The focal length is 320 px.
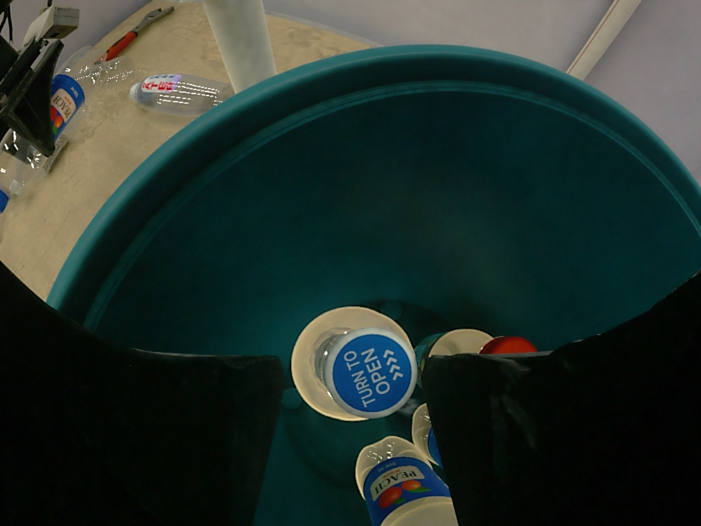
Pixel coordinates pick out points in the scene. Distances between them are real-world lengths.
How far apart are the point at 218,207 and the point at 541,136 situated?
0.10 metres

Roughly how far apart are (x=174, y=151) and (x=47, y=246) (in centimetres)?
48.8

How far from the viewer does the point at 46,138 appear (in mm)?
200

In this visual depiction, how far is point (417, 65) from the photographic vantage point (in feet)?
0.20

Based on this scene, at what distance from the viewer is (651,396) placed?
0.67 inches

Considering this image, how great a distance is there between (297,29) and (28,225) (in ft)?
1.85

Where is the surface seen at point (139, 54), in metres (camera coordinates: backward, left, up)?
(-0.417, 0.407, 0.401)

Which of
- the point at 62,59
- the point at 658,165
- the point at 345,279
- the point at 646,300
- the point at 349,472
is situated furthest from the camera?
the point at 62,59

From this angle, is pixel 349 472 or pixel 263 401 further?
pixel 349 472

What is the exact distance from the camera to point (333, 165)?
83 millimetres

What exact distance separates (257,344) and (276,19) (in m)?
0.57

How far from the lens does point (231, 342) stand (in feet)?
0.41

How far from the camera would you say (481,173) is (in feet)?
0.35

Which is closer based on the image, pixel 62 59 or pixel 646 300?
pixel 646 300

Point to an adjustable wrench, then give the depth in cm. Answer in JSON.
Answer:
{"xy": [125, 38], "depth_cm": 41.0}

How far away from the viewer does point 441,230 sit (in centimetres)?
15.4

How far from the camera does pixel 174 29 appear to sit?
17.28 inches

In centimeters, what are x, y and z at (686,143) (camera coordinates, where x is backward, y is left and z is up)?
(-24.9, -49.7, 17.7)
